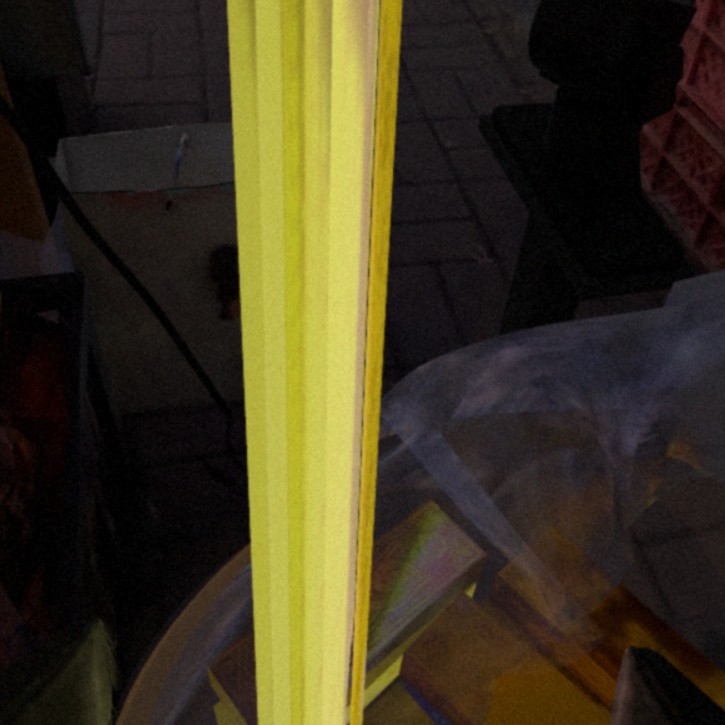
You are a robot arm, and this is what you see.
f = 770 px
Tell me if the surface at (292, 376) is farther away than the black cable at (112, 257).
no
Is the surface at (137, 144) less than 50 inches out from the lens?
yes
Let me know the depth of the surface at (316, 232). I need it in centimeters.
approximately 10.2 centimeters
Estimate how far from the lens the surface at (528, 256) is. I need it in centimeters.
approximately 60.6 centimeters
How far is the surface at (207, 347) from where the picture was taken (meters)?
approximately 0.865 meters
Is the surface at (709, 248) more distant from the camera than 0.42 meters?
yes
